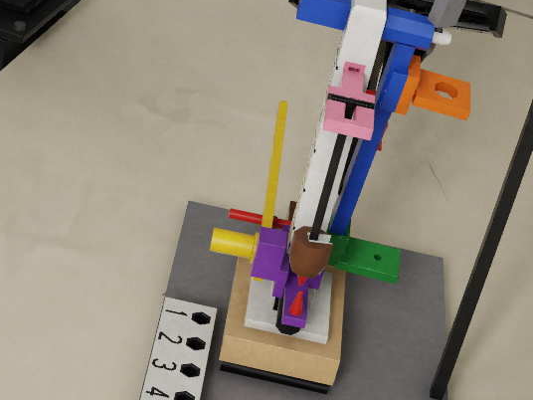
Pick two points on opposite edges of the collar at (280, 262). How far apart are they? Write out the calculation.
Actual size ≈ 5.3 cm
Edge pixels: (259, 230), (307, 303)
Size in the image = √((307 − 259)² + (303 − 230)²) = 87 px
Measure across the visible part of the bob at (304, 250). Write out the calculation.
Actual size ≈ 2.4 cm
Edge pixels: (289, 247), (329, 257)
Size in the image = √((329 − 289)² + (257 − 247)²) = 41 px
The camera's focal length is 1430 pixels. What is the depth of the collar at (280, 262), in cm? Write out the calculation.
Distance = focal length × actual size ÷ size in the image = 1430 × 5.3 ÷ 87 = 87.1 cm
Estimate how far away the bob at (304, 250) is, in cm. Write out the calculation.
Distance = focal length × actual size ÷ size in the image = 1430 × 2.4 ÷ 41 = 83.7 cm
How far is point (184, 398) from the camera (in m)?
0.845
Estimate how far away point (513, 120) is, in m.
1.263
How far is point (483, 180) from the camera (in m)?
1.165
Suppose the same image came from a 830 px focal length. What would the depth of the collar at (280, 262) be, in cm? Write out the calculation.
Distance = focal length × actual size ÷ size in the image = 830 × 5.3 ÷ 87 = 50.6 cm
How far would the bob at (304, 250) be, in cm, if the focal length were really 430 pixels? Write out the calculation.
Distance = focal length × actual size ÷ size in the image = 430 × 2.4 ÷ 41 = 25.2 cm
